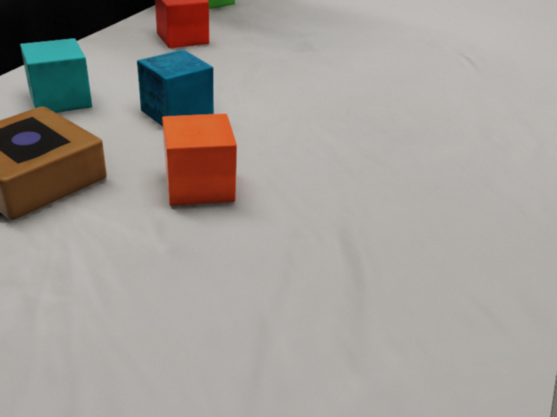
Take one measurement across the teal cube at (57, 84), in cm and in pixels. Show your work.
Physical size ≈ 7.4 cm
Edge pixels: (51, 40), (61, 111)
Size in the image = √((61 − 51)² + (111 − 40)²) = 72 px
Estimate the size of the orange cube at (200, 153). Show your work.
Physical size ≈ 7.4 cm
Edge pixels: (198, 114), (204, 203)
Size in the image = √((204 − 198)² + (203 − 114)²) = 89 px
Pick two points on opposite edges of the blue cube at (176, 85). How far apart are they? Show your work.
Physical size ≈ 7.7 cm
Edge pixels: (140, 94), (213, 78)
Size in the image = √((213 − 140)² + (94 − 78)²) = 75 px
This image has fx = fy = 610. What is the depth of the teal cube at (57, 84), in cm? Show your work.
Depth = focal length × physical size / size in the image = 610 × 7.4 / 72 = 62.7 cm
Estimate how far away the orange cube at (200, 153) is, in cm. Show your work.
Depth = focal length × physical size / size in the image = 610 × 7.4 / 89 = 50.7 cm
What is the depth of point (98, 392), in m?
0.344
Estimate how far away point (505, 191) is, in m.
0.538
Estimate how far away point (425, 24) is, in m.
0.889
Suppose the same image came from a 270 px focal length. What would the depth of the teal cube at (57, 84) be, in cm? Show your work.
Depth = focal length × physical size / size in the image = 270 × 7.4 / 72 = 27.8 cm
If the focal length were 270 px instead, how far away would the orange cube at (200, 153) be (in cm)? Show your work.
Depth = focal length × physical size / size in the image = 270 × 7.4 / 89 = 22.4 cm
